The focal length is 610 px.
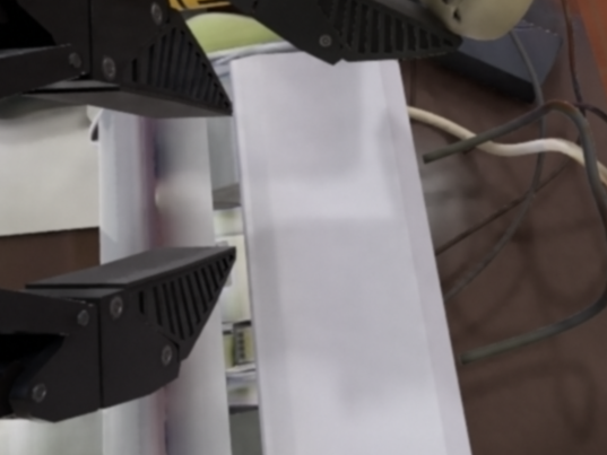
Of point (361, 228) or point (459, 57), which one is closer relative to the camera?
point (361, 228)

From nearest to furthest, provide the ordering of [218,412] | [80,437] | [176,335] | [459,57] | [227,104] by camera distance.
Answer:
[176,335] → [227,104] → [218,412] → [80,437] → [459,57]

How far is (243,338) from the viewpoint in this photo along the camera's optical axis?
301 mm

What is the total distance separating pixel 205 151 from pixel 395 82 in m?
0.105

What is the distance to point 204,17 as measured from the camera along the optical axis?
343 millimetres

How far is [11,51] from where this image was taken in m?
0.121

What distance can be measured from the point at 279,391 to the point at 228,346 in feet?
0.177

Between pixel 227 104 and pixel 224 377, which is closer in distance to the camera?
pixel 227 104

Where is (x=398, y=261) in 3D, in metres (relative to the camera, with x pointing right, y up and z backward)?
(0.045, -0.016, -0.281)

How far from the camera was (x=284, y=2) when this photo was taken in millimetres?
214

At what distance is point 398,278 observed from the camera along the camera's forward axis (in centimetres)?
27.9

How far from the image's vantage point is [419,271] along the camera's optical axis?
284 millimetres

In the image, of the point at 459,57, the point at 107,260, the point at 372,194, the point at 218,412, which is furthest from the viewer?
the point at 459,57

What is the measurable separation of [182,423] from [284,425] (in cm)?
4.0

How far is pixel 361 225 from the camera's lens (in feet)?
0.937

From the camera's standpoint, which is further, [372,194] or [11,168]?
[11,168]

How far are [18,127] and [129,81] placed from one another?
363mm

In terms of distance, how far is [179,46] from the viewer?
17.3 centimetres

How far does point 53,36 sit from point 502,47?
0.347m

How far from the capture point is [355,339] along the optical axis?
0.272 m

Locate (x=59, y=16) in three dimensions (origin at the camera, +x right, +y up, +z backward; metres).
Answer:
(-0.046, 0.041, -0.124)

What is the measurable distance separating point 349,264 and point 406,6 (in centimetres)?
11.8

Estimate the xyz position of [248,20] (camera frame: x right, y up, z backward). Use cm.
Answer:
(-3.0, 11.5, -33.7)
